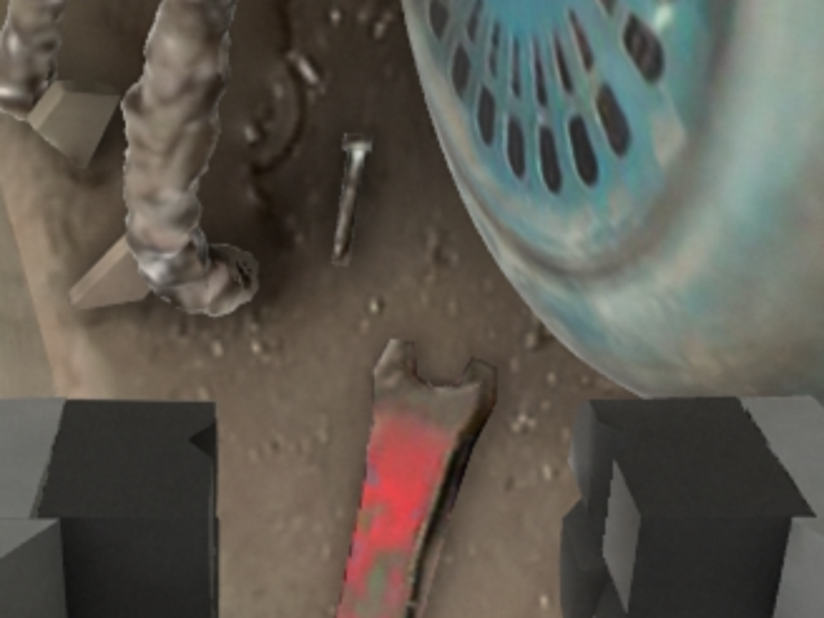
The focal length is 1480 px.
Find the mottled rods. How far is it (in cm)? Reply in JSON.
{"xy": [169, 106], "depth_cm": 33.8}
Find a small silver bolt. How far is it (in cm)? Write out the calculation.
Position in the image: (360, 141)
Edges: (334, 263), (359, 133)
Size in the image = √((359 - 334)² + (263 - 133)²) = 132 px
Physical size ≈ 3.6 cm
Distance from the camera = focal length × physical size / size in the image = 1480 × 3.6 / 132 = 40.4 cm
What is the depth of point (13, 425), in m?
0.090
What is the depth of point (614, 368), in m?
0.313
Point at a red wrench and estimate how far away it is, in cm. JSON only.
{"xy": [435, 425], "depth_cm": 41.4}
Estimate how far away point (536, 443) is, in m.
0.423
